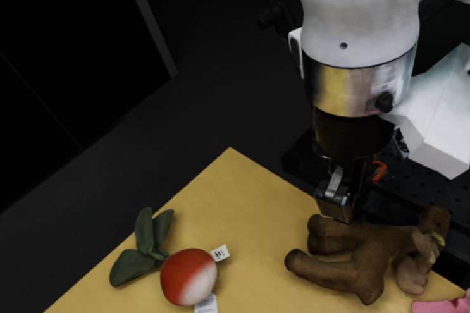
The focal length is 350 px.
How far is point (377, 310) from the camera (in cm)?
45.8
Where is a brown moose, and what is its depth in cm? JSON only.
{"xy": [379, 251], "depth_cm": 44.2}
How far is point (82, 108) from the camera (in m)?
1.89
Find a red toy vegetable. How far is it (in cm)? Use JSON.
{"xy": [188, 283], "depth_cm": 47.3}
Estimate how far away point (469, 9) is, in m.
0.81
